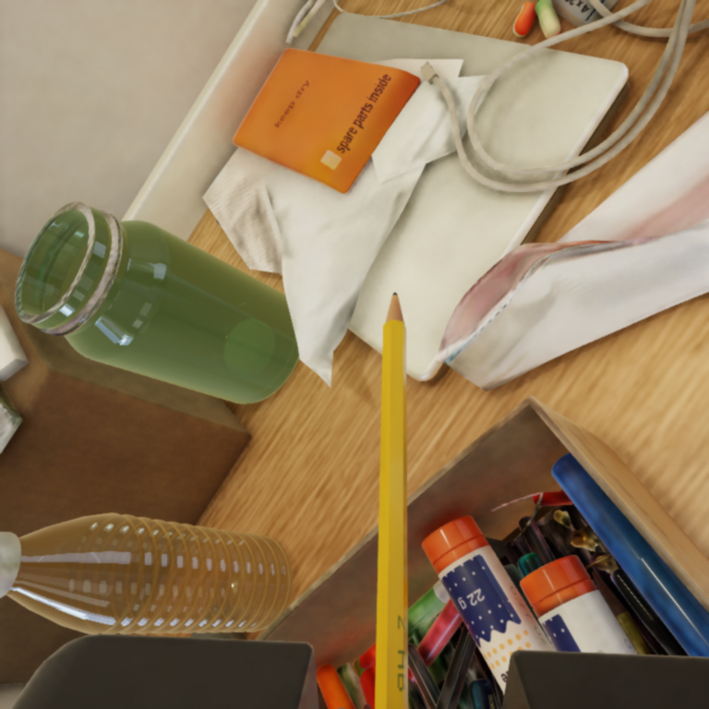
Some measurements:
Depth-wise, of the tangled cables at (428,72) and the amber plastic bottle at (209,593), the nearer is the amber plastic bottle.
The actual distance between the white crumpled sheet at (323,262) and the amber plastic bottle at (209,593) is close to 22 cm.
The crumpled white packaging at (657,222) is more remote from the camera than the glue stick at (471,570) by 8 cm.
